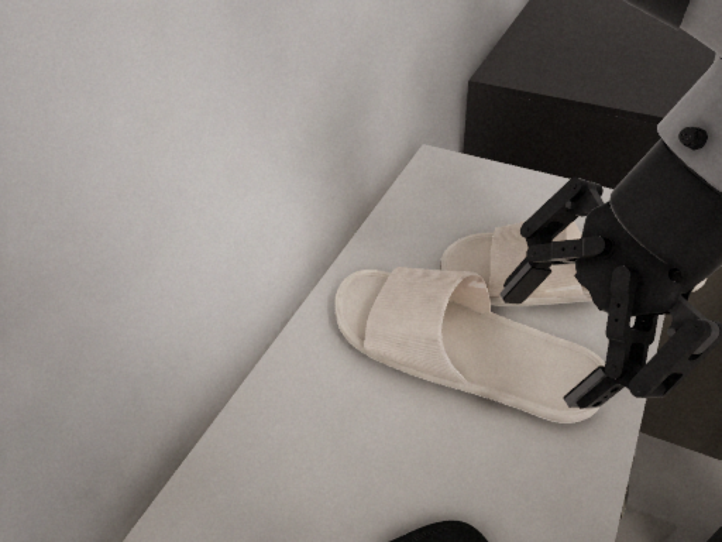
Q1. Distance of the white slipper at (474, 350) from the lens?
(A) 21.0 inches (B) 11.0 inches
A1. A

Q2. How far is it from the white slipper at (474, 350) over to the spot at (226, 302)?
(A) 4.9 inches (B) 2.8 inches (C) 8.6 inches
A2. C

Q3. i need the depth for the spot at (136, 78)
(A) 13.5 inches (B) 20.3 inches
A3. A

